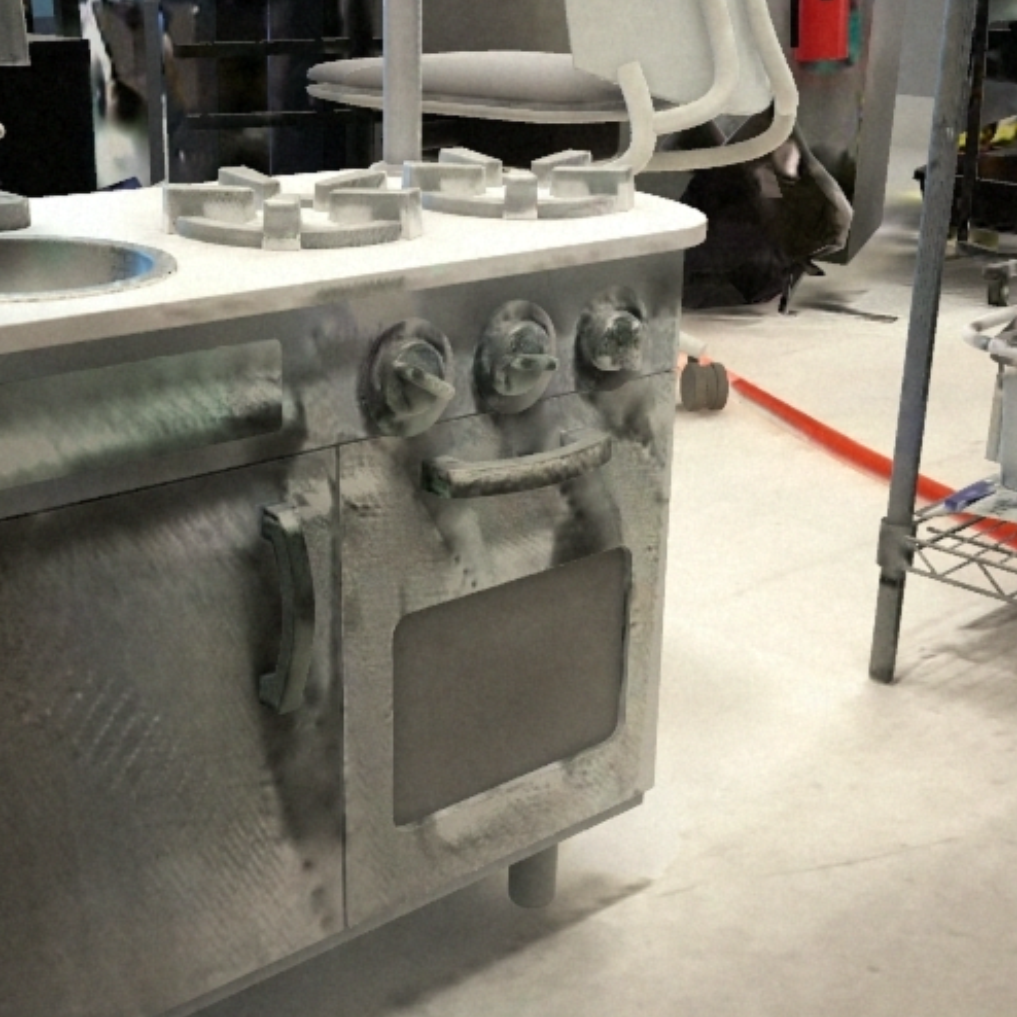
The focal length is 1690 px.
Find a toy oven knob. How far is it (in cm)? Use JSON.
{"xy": [624, 332], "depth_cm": 92.9}
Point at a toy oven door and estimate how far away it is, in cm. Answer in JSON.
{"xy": [540, 530], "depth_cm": 95.1}
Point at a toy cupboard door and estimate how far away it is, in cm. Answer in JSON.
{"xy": [36, 830], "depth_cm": 77.1}
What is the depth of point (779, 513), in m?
1.893
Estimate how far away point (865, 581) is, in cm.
169.7
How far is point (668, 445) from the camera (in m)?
1.009
